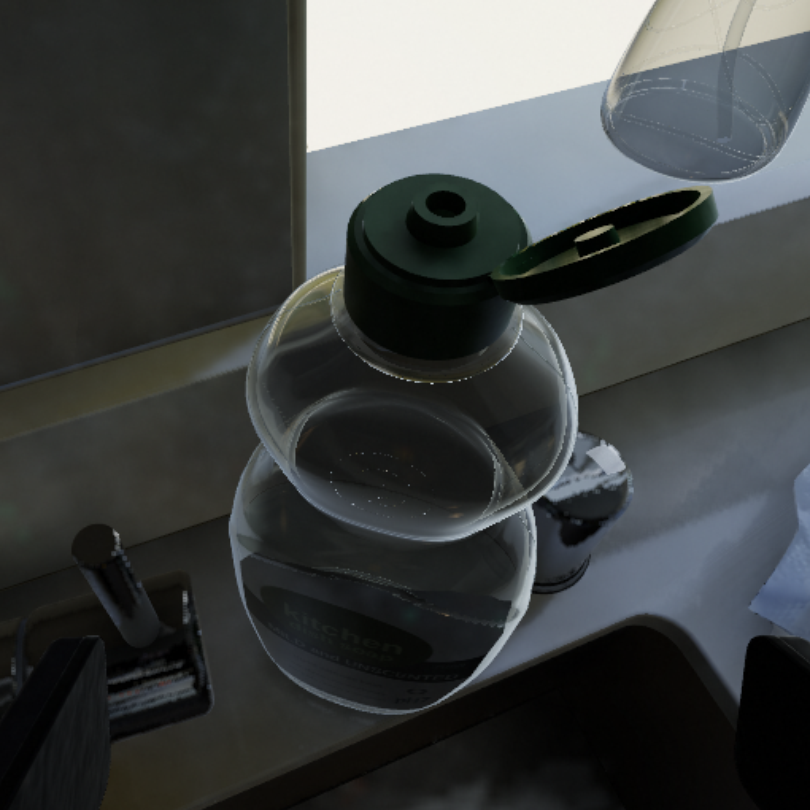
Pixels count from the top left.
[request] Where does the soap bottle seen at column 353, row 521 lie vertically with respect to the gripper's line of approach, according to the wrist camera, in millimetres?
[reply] Up 4 millimeters
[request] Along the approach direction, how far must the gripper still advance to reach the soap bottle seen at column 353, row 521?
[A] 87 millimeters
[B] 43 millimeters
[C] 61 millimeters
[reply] B
